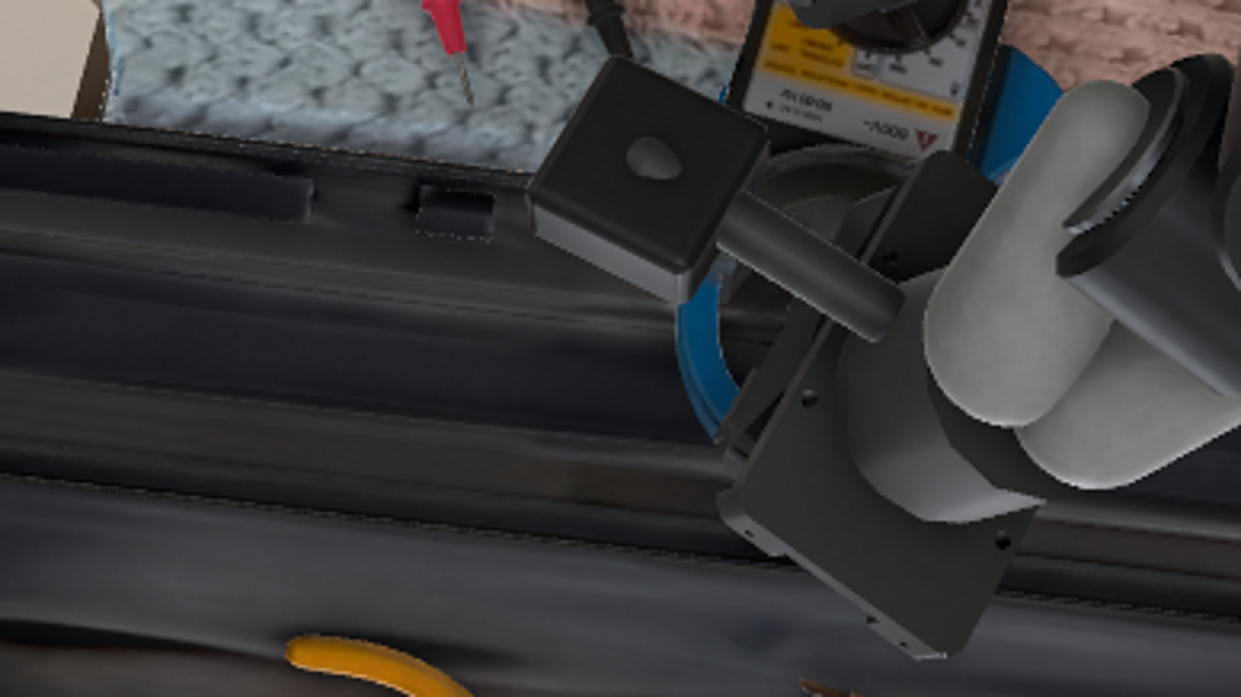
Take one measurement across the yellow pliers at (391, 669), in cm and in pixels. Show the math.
Actual size ≈ 4.5 cm
Opposite edges: (288, 643), (463, 688)
Size in pixels = √((463 − 288)² + (688 − 643)²) = 181 px
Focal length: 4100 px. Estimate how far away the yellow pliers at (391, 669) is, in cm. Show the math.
Depth = focal length × actual size / size in pixels = 4100 × 4.5 / 181 = 101.9 cm
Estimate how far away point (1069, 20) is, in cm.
110.9
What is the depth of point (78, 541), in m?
1.036
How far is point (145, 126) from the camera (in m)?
1.089
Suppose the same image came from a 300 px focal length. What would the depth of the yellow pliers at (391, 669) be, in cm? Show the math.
Depth = focal length × actual size / size in pixels = 300 × 4.5 / 181 = 7.5 cm
